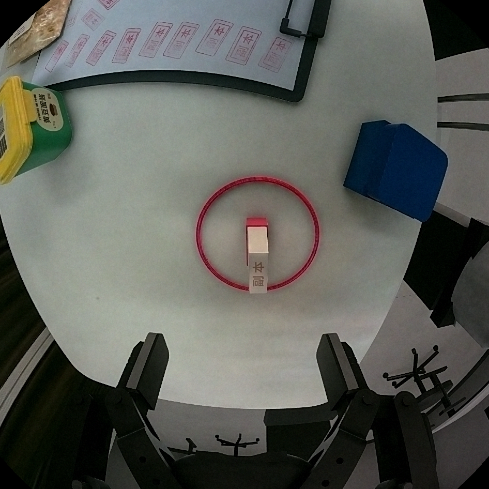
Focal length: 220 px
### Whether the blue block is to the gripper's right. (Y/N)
Y

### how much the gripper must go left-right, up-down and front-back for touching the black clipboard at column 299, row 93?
That's 45 millimeters to the right, 146 millimeters up and 99 millimeters forward.

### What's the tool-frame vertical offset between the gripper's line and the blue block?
Roughly 99 millimeters up.

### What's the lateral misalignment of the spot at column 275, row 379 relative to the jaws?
Around 51 millimeters to the right.

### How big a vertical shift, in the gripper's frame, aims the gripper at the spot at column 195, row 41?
Offset is 198 millimeters up.

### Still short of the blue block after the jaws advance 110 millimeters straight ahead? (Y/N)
N

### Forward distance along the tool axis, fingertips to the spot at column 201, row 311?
Something like 109 millimeters.

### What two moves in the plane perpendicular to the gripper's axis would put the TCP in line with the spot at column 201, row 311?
Aligning the claw with the spot at column 201, row 311 in gripper coordinates takes 49 millimeters to the left and 76 millimeters down.

